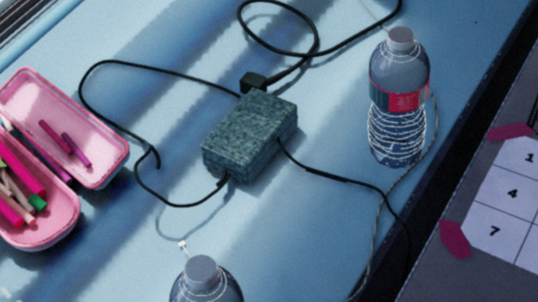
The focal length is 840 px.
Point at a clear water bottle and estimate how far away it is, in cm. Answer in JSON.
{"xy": [392, 101], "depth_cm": 91.1}
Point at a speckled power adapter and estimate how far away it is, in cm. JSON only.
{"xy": [254, 130], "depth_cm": 101.9}
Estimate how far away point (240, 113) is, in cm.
104.4
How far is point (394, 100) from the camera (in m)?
0.909
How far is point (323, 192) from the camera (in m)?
0.985
